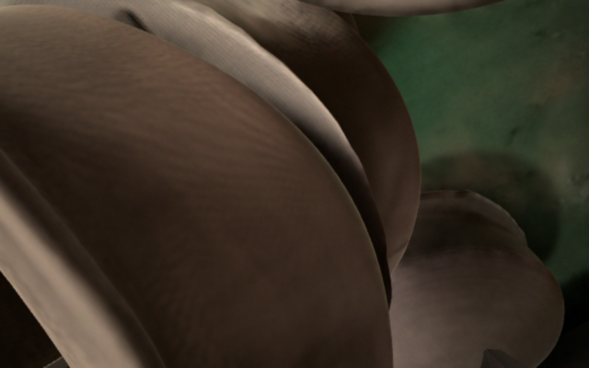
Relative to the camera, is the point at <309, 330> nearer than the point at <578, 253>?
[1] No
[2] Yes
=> [2]
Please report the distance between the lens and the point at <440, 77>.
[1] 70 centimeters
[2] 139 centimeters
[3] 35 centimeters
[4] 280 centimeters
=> [3]
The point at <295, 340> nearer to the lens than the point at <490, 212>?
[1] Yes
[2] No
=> [1]
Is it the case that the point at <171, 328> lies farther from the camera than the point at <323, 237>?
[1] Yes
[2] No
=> [2]
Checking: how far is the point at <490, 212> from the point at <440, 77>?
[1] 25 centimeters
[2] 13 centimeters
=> [2]
